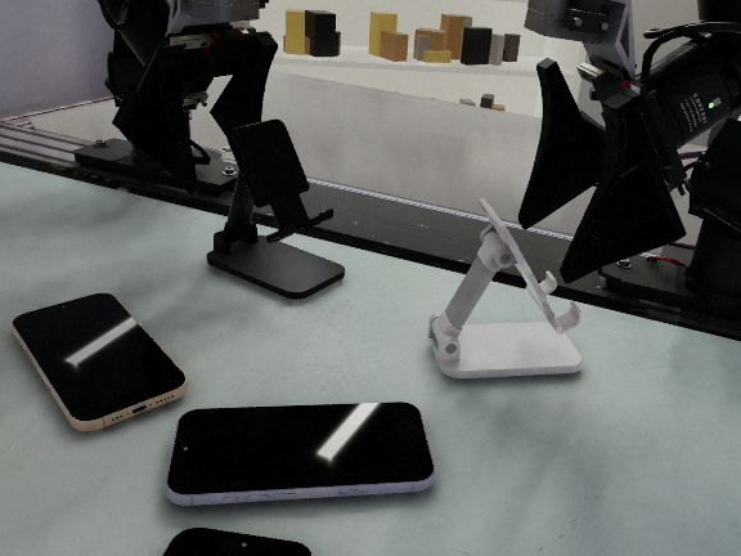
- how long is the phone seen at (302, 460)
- 14.6 centimeters.
